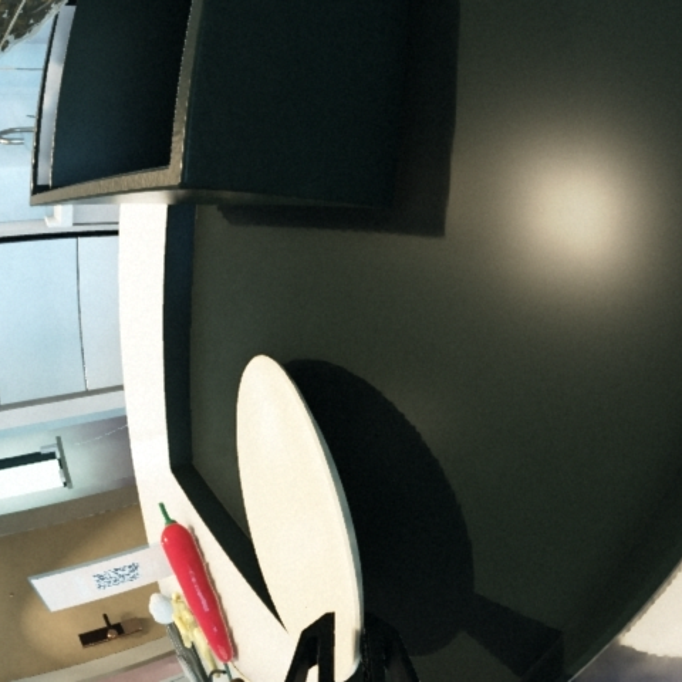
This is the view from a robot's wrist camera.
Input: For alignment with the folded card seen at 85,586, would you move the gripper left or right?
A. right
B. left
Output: B
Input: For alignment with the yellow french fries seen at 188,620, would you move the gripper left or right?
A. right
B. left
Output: B
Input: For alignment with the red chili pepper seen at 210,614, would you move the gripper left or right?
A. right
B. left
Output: B
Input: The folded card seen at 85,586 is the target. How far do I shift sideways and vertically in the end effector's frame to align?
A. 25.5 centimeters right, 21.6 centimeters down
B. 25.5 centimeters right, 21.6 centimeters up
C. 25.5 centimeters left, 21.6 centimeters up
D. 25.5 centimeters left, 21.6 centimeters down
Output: D
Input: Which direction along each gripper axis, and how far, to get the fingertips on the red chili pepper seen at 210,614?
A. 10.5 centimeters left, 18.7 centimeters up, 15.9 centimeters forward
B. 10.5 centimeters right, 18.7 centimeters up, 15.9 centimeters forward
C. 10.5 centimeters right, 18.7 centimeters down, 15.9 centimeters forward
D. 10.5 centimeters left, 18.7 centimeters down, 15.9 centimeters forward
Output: D
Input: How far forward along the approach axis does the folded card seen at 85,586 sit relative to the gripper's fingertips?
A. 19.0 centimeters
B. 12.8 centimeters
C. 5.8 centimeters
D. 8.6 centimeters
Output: A
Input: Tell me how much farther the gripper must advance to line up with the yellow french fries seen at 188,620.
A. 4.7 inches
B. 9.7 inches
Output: B
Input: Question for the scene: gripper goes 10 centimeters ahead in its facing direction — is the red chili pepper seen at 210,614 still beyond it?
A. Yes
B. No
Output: A
